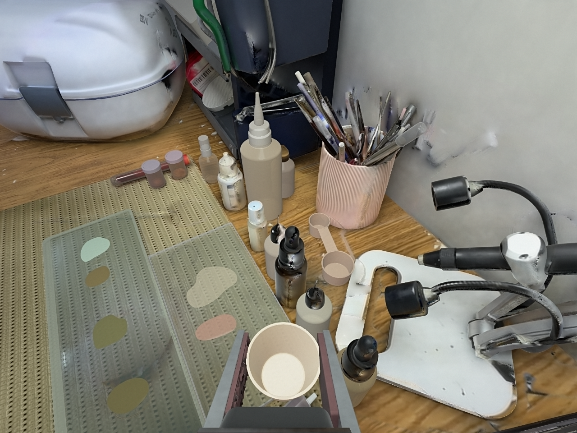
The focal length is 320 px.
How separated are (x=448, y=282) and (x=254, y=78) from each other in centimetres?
29.9

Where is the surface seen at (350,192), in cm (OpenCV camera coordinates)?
(6.6, -2.5, 34.0)

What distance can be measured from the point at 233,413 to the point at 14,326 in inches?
13.39

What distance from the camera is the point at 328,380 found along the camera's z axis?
0.133 m

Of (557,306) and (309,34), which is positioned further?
(309,34)

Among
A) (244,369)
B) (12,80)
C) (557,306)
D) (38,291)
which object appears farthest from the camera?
(12,80)

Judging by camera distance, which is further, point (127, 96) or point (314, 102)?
point (127, 96)

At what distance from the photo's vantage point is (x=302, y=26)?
1.011 ft

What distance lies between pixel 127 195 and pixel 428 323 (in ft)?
1.265

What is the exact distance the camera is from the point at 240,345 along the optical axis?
0.512 feet

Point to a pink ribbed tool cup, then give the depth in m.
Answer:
(343,197), 0.347 m

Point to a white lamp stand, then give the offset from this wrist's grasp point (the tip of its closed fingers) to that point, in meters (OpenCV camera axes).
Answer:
[436, 358], offset (0.129, 0.051, 0.100)

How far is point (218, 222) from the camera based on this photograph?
386 millimetres

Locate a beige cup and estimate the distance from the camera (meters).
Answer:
[278, 362], 0.183 meters

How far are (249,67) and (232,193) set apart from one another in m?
0.141

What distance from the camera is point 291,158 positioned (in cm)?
43.2

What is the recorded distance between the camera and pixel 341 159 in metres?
0.313

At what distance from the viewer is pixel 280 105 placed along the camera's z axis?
16.00 inches

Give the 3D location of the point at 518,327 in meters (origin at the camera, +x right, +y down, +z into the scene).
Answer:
(0.173, 0.084, 0.239)

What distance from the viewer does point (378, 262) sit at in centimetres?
34.0
